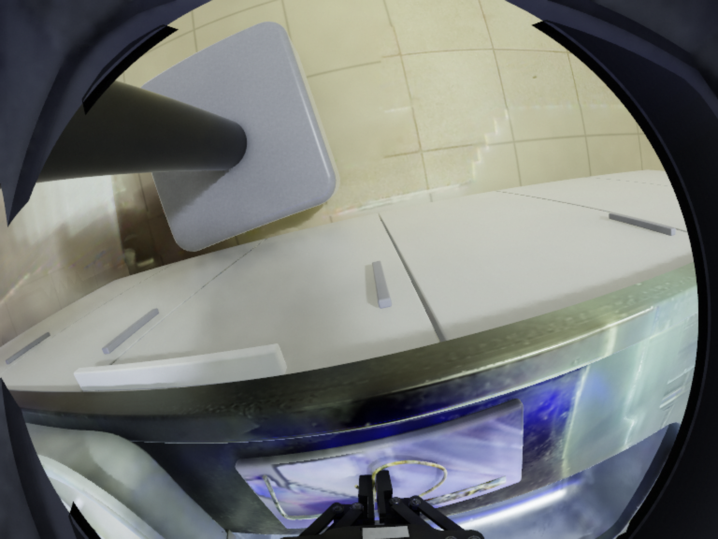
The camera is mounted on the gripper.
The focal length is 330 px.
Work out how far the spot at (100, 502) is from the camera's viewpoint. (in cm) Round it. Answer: 10
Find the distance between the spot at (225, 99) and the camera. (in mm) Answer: 691
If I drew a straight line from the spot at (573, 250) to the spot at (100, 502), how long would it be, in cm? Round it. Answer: 45
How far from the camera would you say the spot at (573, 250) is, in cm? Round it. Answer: 31
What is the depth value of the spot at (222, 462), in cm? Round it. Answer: 18
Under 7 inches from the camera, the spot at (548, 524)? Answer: No
